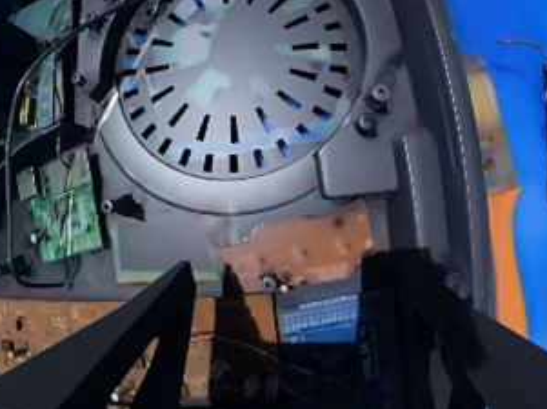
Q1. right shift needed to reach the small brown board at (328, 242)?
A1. Yes

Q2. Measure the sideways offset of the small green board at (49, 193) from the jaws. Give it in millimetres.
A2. Left: 119mm

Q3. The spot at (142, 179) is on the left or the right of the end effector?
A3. Left

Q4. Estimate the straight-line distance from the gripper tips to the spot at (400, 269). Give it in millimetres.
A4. Roughly 50mm

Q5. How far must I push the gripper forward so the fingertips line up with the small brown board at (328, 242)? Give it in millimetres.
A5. Roughly 28mm

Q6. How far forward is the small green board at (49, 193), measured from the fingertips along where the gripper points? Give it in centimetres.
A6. Roughly 3.7cm

